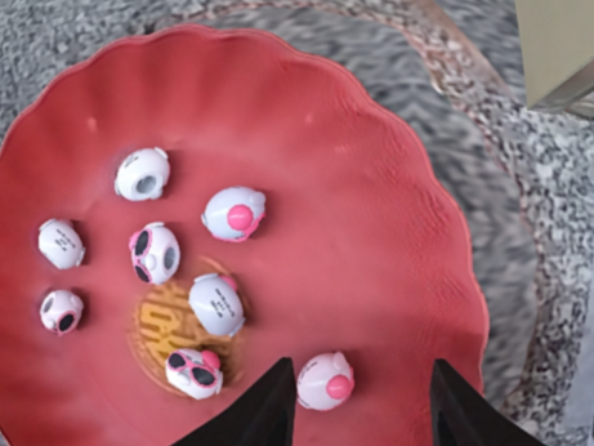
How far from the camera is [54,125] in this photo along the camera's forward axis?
0.159 metres

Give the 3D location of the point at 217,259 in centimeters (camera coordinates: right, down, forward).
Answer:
(-3.7, 1.6, 17.4)

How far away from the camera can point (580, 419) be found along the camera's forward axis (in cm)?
14.3

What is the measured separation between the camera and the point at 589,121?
0.151 metres

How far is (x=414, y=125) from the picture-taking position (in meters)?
0.166

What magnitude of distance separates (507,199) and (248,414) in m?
0.148

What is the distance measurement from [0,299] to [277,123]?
7.10 inches

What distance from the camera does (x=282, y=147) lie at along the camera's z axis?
6.56 inches

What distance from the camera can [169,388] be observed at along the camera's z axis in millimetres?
177

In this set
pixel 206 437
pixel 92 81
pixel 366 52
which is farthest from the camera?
pixel 366 52

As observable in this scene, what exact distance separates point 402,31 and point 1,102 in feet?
0.886

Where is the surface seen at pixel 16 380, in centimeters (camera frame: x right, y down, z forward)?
(-16.7, 8.0, 16.5)

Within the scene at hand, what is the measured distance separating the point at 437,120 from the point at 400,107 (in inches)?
0.73

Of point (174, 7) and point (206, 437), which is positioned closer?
point (206, 437)

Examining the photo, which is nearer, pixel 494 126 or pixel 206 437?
pixel 206 437

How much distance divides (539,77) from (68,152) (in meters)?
0.232

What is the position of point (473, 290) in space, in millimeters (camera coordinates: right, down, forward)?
(57, 21, 111)

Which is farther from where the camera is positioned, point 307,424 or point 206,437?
point 307,424

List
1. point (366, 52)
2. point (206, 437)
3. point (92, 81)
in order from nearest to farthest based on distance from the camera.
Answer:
point (206, 437) → point (92, 81) → point (366, 52)

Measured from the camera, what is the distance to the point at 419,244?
0.452ft

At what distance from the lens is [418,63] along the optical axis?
0.548ft

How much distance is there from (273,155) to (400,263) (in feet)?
0.241

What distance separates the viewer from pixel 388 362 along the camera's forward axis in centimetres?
15.5
